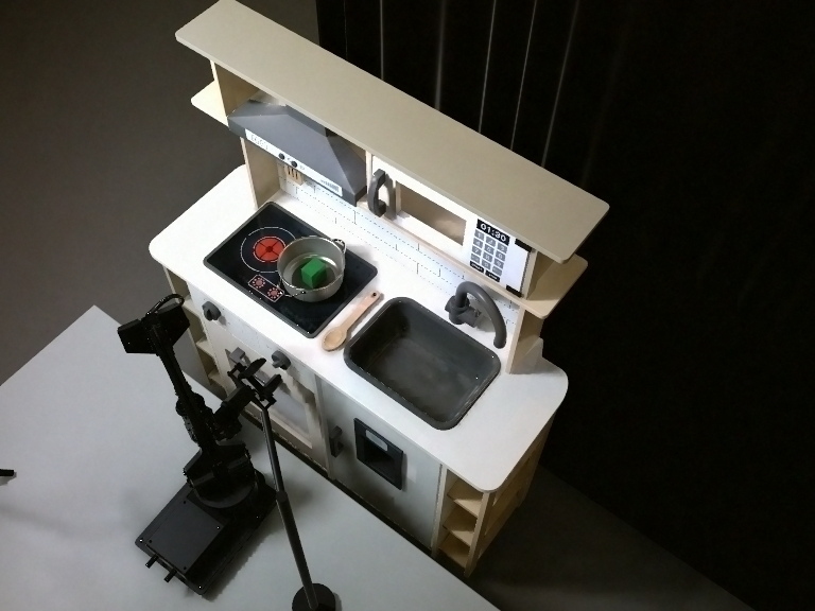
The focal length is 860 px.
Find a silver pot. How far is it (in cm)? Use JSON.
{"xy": [298, 258], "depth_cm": 160.0}
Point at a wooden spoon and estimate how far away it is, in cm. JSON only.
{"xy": [333, 338], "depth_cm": 151.2}
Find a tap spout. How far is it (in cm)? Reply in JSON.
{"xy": [497, 318], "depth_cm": 139.8}
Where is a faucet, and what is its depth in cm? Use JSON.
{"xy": [464, 314], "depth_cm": 150.5}
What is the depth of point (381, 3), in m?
2.241
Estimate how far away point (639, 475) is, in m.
1.968
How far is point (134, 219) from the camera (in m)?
2.362
